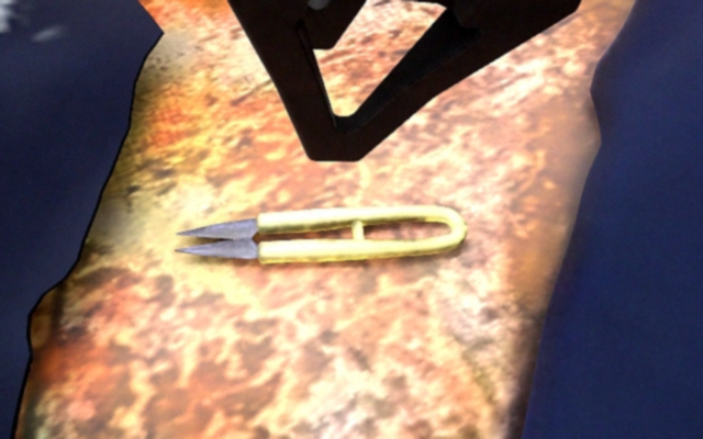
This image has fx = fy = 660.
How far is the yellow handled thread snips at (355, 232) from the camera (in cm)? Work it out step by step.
Real size: about 8.7 cm
Endpoints: (232, 239), (467, 227)
Apparent size = sqrt((467 - 232)^2 + (239 - 227)^2) = 235 px
Depth = focal length * real size / apparent size = 660 * 8.7 / 235 = 24.4 cm
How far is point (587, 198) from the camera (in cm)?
25.4
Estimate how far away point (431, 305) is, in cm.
23.5
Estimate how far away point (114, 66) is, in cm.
25.2
